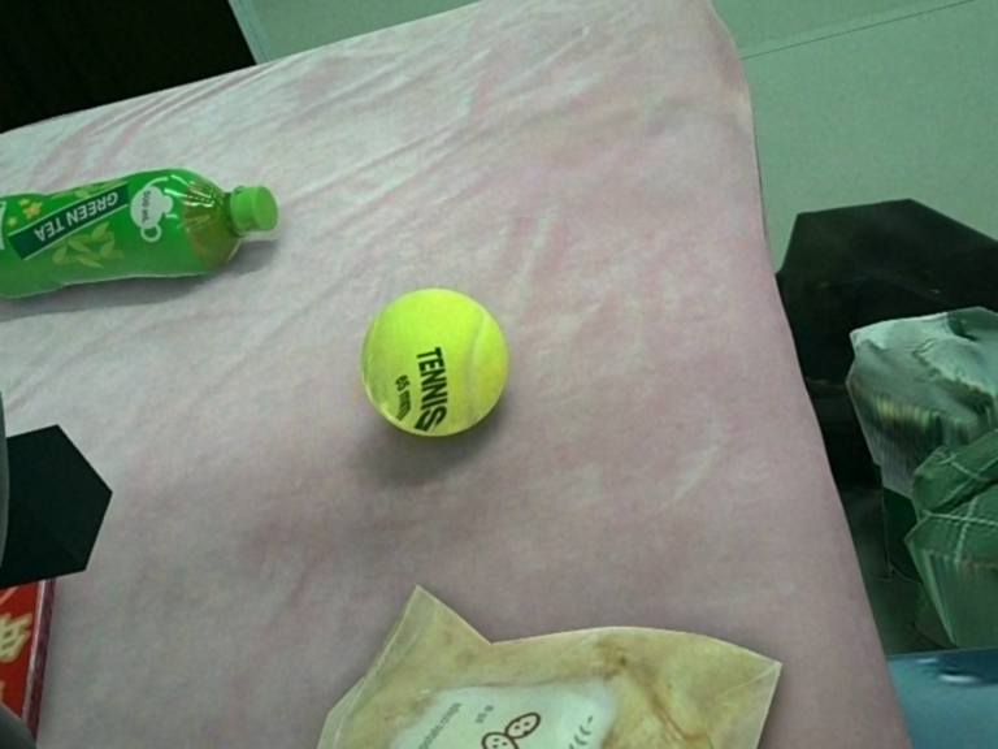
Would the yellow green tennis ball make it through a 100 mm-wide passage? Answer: Yes
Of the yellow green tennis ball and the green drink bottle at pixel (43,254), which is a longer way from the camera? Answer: The green drink bottle
